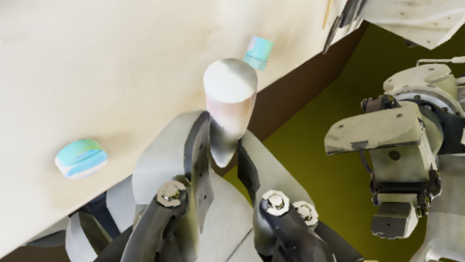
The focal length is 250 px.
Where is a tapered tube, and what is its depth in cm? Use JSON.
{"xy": [230, 93], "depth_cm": 8.1}
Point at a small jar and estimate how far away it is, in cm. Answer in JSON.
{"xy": [257, 53], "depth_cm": 27.6}
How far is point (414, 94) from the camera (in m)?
0.266
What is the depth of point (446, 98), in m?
0.266
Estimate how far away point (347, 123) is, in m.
0.201
